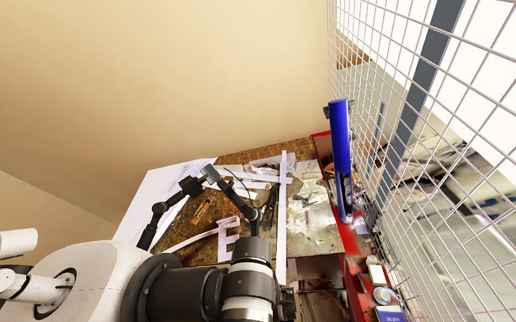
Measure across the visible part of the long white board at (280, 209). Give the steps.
Real size ≈ 64.9 cm
Opposite edges: (280, 169), (280, 285)
Apparent size = 285 − 169 = 116 px
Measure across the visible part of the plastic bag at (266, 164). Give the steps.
Real size ≈ 25.0 cm
Opposite edges: (248, 164), (281, 164)
Apparent size = 281 − 248 = 33 px
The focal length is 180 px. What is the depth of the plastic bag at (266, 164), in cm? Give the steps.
Distance from the camera = focal length × real size ÷ apparent size = 180 × 25.0 ÷ 33 = 136.4 cm
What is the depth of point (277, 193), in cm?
111.3
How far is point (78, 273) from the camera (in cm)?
40.6
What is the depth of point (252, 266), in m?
0.372
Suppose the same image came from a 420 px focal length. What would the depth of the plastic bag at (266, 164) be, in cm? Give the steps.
Distance from the camera = focal length × real size ÷ apparent size = 420 × 25.0 ÷ 33 = 318.2 cm
